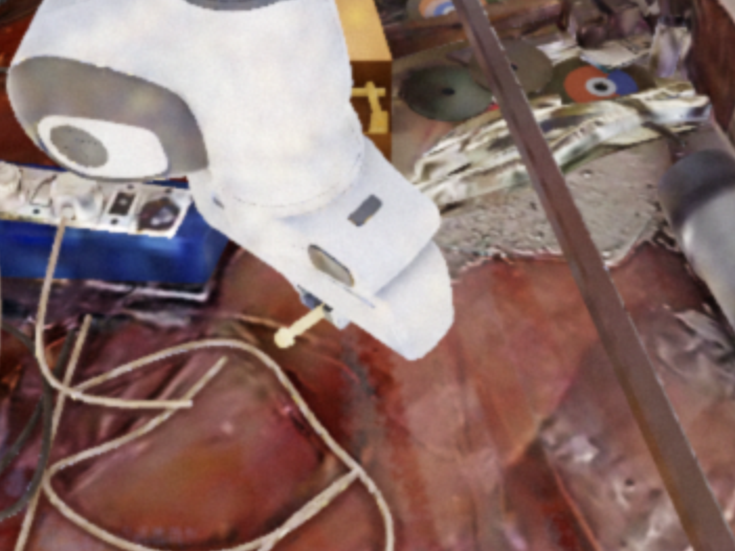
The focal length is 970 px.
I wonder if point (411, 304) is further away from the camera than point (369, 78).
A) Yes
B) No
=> B
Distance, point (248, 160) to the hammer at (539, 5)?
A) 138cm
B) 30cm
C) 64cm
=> C
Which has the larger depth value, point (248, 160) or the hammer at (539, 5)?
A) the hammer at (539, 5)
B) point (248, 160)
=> A
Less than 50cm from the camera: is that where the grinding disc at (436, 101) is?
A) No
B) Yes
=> A
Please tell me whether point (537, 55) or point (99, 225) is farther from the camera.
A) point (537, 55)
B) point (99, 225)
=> A
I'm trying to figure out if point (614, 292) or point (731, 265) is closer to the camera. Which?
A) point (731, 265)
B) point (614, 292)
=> B
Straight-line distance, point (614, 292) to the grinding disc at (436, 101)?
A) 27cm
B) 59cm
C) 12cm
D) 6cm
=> B
